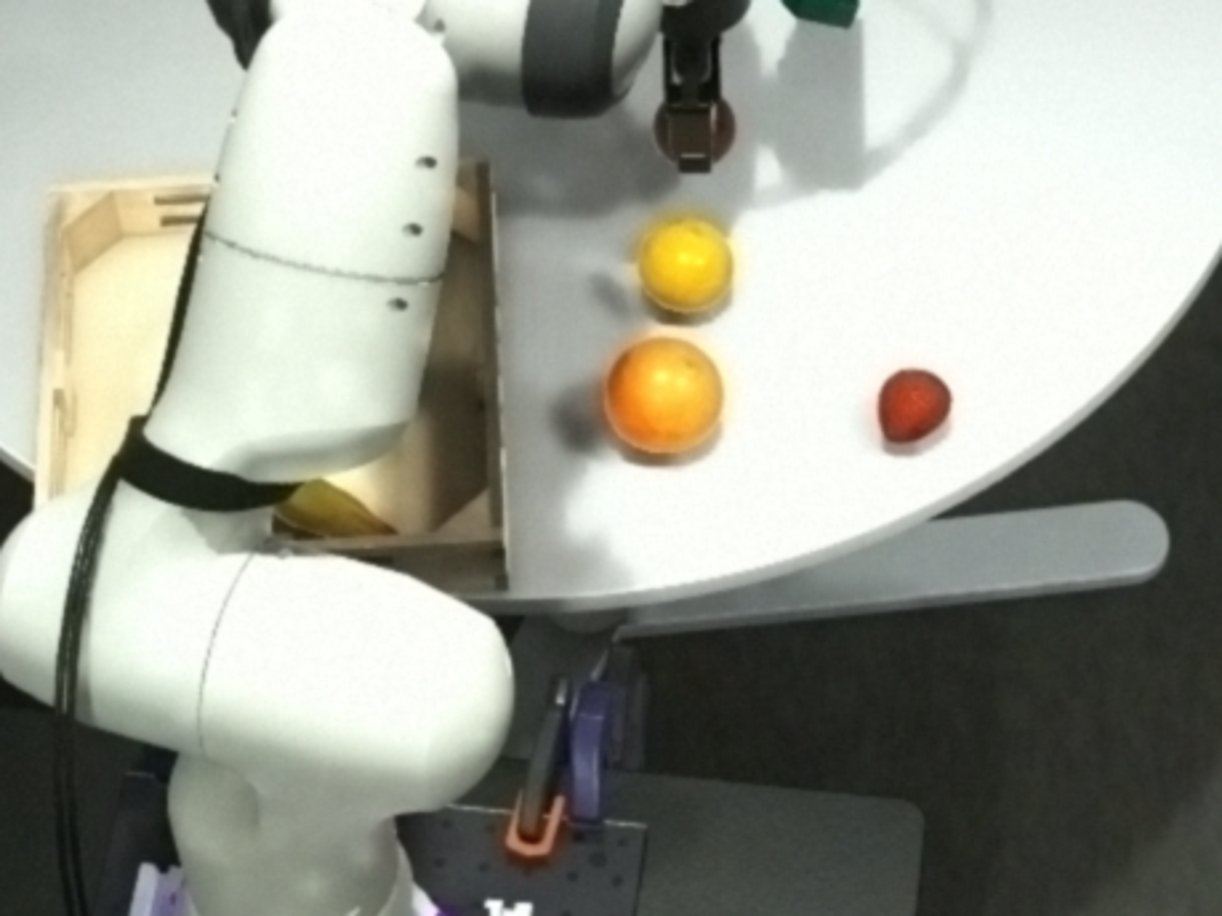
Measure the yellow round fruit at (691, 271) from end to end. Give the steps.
Physical size ≈ 5.9 cm
Endpoints: (652, 231), (718, 298)
Size in the image = √((718 - 652)² + (298 - 231)²) = 94 px
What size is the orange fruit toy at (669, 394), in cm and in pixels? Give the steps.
Physical size ≈ 7.2 cm
Endpoints: (605, 394), (723, 394)
Size in the image = 723 - 605 = 118 px
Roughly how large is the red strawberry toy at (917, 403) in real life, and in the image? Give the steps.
Physical size ≈ 4.4 cm
Endpoints: (879, 413), (950, 395)
Size in the image = √((950 - 879)² + (413 - 395)²) = 73 px
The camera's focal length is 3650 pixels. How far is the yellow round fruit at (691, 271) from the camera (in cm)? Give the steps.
Depth = focal length × physical size / size in the image = 3650 × 5.9 / 94 = 229.1 cm
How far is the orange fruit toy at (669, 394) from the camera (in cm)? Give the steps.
Depth = focal length × physical size / size in the image = 3650 × 7.2 / 118 = 222.7 cm
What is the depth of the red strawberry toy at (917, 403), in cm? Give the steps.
Depth = focal length × physical size / size in the image = 3650 × 4.4 / 73 = 220.0 cm
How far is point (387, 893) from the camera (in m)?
1.851
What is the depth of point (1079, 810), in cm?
296.8
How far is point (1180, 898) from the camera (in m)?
2.919
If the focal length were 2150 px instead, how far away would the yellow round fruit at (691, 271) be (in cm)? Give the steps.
Depth = focal length × physical size / size in the image = 2150 × 5.9 / 94 = 134.9 cm
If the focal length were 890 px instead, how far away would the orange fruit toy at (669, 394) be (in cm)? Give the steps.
Depth = focal length × physical size / size in the image = 890 × 7.2 / 118 = 54.3 cm
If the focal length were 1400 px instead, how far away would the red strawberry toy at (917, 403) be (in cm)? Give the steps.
Depth = focal length × physical size / size in the image = 1400 × 4.4 / 73 = 84.4 cm
